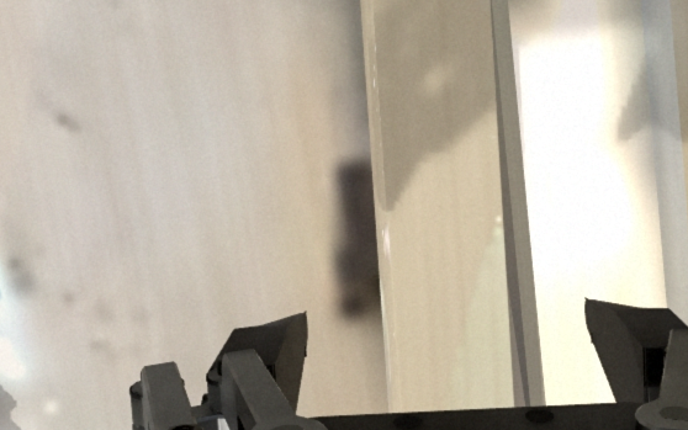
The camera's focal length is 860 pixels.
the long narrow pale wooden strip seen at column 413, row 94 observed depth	9.8 in.
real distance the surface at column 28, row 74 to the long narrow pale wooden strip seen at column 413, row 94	4.7 in.
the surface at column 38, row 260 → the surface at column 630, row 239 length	7.6 in.
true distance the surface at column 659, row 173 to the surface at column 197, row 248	6.1 in.
